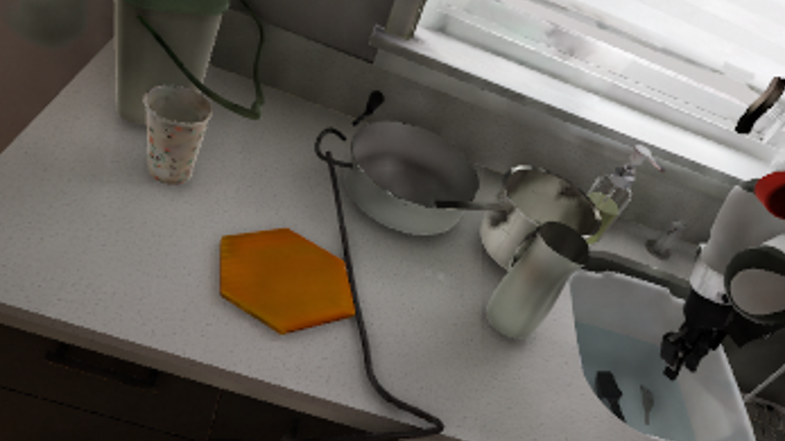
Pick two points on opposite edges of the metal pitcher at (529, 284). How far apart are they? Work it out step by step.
Real size ≈ 17.8 cm
Edges: (496, 329), (572, 228)
Size in the image = √((572 − 496)² + (329 − 228)²) = 126 px
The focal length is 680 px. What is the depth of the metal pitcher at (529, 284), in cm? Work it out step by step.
Distance from the camera = focal length × real size / size in the image = 680 × 17.8 / 126 = 96.1 cm
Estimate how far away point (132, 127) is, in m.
1.024
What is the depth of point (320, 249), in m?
0.970
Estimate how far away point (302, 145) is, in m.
1.138
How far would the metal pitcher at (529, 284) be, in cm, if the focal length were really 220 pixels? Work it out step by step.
Distance from the camera = focal length × real size / size in the image = 220 × 17.8 / 126 = 31.1 cm
